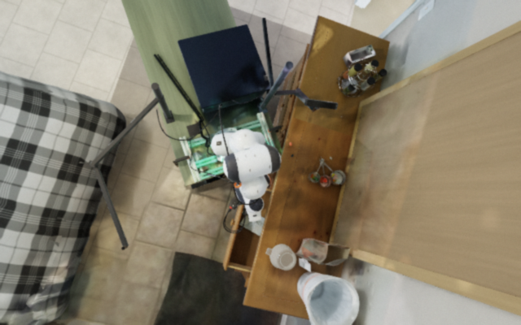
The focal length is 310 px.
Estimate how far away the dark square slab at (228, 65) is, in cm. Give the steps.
Real size: about 40.5 cm
Endpoints: (190, 79), (258, 55)
Apparent size = sqrt((258 - 190)^2 + (79 - 55)^2) = 72 px
Depth = focal length * real size / apparent size = 310 * 40.5 / 72 = 174.4 cm
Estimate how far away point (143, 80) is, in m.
2.582
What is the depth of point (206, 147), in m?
1.832
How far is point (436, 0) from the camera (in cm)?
162.7
